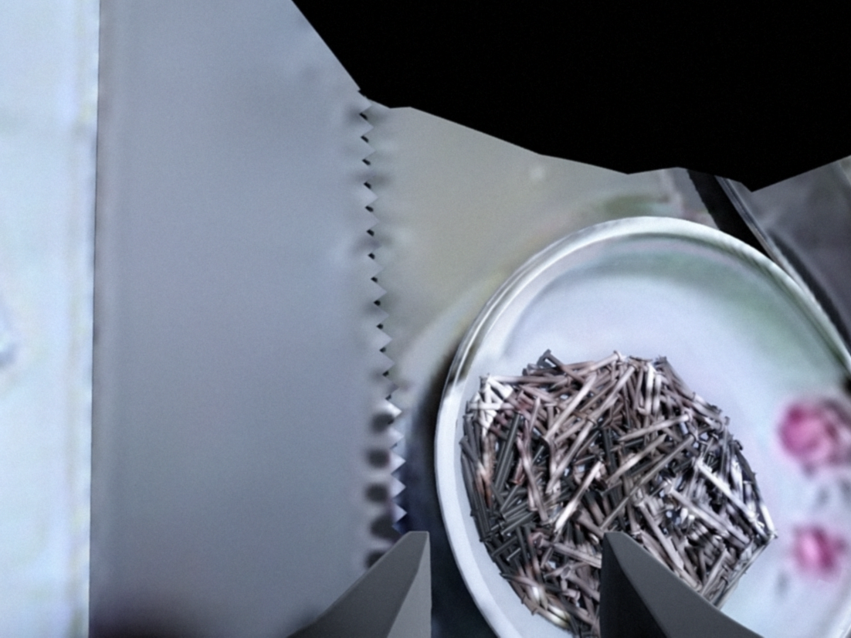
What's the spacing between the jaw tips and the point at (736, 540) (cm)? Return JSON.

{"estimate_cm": 10.8}

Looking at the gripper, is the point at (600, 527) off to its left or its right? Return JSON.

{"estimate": "right"}

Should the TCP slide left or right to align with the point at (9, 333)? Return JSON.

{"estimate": "left"}

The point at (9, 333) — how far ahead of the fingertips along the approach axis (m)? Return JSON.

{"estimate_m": 0.056}

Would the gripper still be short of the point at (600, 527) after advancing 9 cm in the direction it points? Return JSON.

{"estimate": false}

